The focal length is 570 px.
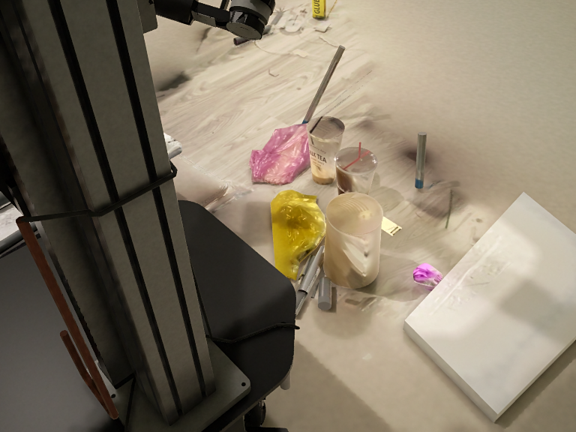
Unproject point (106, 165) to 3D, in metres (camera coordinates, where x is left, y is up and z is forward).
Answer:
(0.157, 0.044, 0.496)

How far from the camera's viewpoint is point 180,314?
66.6cm

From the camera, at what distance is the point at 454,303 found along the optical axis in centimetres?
129.9

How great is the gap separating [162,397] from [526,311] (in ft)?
2.90

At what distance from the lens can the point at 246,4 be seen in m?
1.12

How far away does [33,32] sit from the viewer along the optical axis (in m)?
0.38

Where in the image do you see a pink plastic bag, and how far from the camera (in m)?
[289,148], 1.728 m

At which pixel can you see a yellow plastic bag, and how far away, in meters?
(295,231), 1.466 meters

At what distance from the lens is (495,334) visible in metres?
1.24

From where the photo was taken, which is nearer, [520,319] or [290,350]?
[290,350]

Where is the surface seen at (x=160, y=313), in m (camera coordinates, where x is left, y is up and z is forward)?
(0.142, -0.109, 0.639)

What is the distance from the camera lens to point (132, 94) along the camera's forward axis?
1.566 feet

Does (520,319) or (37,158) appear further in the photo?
(520,319)

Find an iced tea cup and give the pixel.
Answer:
[348,162]

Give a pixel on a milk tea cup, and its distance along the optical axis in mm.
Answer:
(319, 136), 1522 mm

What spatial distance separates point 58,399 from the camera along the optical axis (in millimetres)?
833

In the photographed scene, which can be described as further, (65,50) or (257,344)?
(257,344)

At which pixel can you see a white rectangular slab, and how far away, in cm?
(499,346), 121.7 cm

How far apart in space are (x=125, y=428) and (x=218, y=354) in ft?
0.54

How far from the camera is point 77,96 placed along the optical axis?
16.95 inches

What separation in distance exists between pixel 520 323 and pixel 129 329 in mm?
923

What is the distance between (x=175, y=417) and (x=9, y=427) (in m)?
0.24
